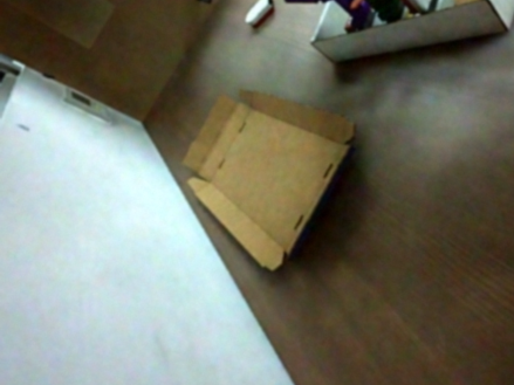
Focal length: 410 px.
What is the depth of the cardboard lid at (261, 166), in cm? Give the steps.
Actual size ≈ 25.0 cm
Edge pixels: (227, 228), (298, 103)
Size in pixels = √((298 − 227)² + (228 − 103)²) = 144 px
Distance from the camera = focal length × actual size / size in pixels = 410 × 25.0 / 144 = 71.2 cm
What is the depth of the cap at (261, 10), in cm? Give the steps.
Actual size ≈ 8.7 cm
Edge pixels: (248, 24), (273, 0)
Size in pixels = √((273 − 248)² + (24 − 0)²) = 35 px
Distance from the camera = focal length × actual size / size in pixels = 410 × 8.7 / 35 = 101.9 cm
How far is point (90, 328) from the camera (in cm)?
38.0
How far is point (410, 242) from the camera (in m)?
0.458
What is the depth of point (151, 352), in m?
0.397
